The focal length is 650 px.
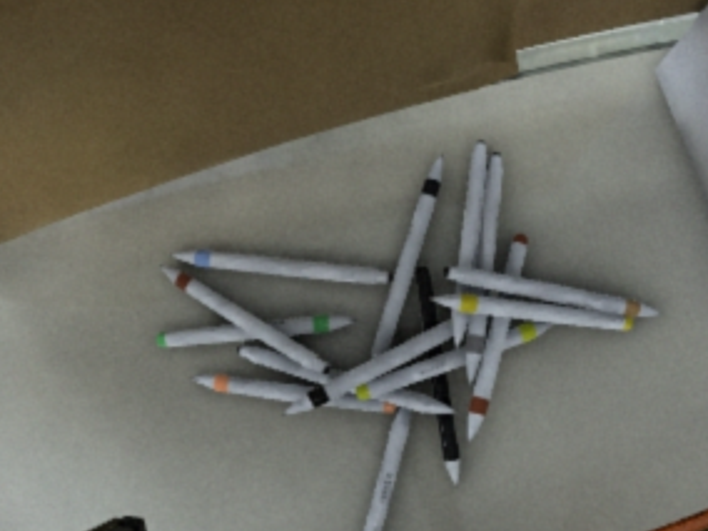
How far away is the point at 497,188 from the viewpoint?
1.227 feet

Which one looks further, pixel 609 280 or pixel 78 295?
pixel 78 295

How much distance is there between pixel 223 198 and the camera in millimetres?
404

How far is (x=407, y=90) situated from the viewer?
13.46 inches

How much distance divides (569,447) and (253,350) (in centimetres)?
19.9

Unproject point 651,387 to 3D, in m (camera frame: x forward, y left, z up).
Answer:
(0.363, -0.181, -0.076)

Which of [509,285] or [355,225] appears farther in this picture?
[355,225]

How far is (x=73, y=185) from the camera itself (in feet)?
1.175

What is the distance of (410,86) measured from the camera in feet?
1.103

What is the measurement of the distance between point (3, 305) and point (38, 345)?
4.1 cm

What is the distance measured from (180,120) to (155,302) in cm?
13.5

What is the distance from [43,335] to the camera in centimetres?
40.7

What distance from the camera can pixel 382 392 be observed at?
35.8cm

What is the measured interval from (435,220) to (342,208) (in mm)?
57

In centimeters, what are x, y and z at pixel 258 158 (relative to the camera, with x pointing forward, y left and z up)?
(40.4, 6.1, 6.7)

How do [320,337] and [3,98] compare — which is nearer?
[3,98]

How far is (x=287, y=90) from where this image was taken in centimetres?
31.2

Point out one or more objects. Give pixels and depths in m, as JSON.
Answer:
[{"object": "pen", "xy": [594, 300], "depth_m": 0.357}, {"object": "white marker", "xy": [255, 390], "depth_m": 0.378}]
